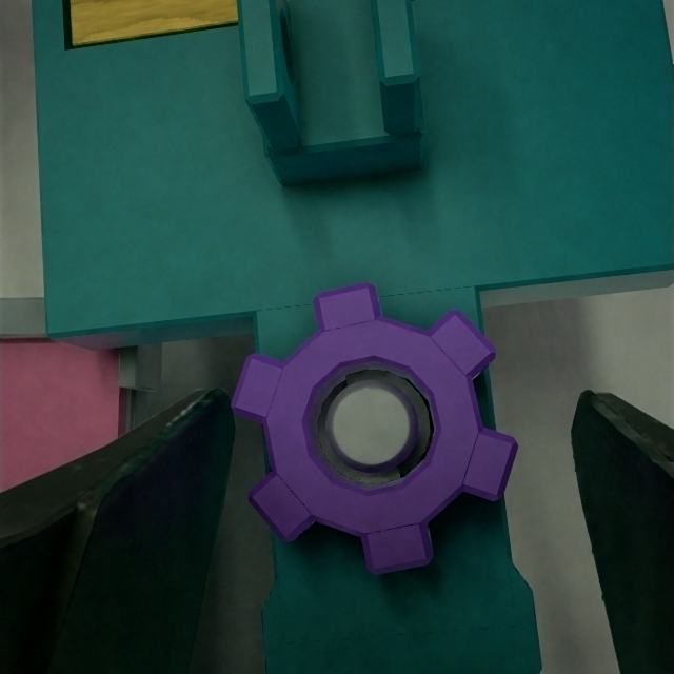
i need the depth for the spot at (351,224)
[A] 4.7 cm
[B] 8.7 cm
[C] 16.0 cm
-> [C]
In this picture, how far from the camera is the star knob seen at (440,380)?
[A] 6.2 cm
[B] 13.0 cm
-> [B]
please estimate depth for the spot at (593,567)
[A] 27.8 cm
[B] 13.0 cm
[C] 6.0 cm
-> [A]
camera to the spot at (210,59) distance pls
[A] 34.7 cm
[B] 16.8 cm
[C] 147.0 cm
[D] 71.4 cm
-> [B]
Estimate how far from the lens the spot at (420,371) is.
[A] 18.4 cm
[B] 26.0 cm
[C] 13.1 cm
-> [C]
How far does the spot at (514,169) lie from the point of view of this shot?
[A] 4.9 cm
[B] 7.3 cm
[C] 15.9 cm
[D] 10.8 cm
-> [C]
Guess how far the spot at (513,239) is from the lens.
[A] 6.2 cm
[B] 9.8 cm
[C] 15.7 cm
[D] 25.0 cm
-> [C]
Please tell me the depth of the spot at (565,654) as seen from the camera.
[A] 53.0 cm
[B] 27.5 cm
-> [B]
